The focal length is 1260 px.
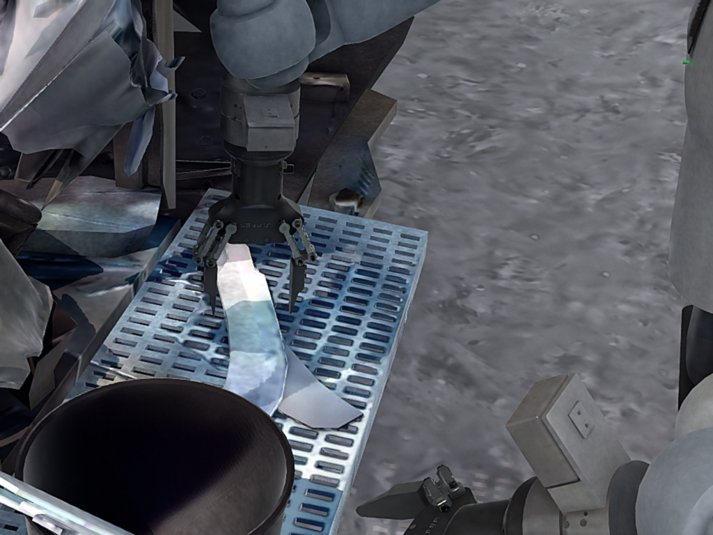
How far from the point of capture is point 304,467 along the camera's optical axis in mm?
1191

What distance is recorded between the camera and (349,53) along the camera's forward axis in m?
2.388

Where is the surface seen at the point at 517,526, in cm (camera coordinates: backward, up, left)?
(-68.3, -14.0, -8.7)

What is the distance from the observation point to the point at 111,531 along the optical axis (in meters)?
0.847

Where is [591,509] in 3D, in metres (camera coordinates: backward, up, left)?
(-0.654, -0.125, -0.122)

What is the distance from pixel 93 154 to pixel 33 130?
7.5cm

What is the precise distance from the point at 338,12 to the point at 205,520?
474 millimetres

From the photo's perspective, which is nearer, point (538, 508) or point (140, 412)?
point (538, 508)

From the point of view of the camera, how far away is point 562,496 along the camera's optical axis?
0.660m

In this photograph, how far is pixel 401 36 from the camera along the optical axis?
98.46 inches

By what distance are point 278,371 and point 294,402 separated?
4.6 cm

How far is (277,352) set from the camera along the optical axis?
1321 mm

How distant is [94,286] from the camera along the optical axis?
1406 mm

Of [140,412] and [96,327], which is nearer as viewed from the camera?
[140,412]

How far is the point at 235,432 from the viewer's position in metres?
1.002

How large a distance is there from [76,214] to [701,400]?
0.797 meters

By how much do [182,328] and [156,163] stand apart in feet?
0.801

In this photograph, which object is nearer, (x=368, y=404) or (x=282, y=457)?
(x=282, y=457)

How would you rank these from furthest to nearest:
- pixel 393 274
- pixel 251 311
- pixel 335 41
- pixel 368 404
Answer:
pixel 393 274 > pixel 251 311 > pixel 368 404 > pixel 335 41

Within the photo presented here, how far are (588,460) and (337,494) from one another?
0.543 metres

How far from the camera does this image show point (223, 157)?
205.1cm

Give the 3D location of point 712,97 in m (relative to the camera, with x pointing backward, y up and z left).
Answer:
(-0.852, 0.115, -0.240)

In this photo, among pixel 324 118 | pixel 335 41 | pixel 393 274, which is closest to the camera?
pixel 335 41
